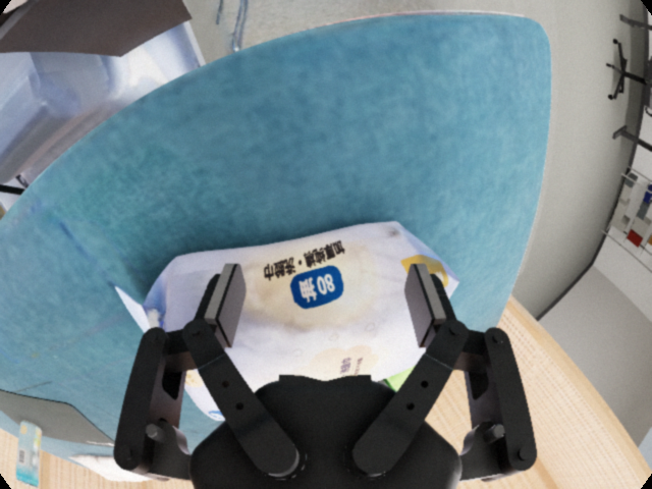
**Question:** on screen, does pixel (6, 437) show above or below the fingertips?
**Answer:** Below.

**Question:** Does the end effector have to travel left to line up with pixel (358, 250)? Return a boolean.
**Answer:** False

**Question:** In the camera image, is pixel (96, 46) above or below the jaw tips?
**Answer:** Above.

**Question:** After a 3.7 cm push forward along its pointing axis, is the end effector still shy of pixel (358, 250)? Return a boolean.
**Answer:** True

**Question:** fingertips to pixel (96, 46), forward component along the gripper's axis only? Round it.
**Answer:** Approximately 20 cm.

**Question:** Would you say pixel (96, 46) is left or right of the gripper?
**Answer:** Left.

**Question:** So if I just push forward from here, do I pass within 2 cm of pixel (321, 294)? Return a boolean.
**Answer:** False

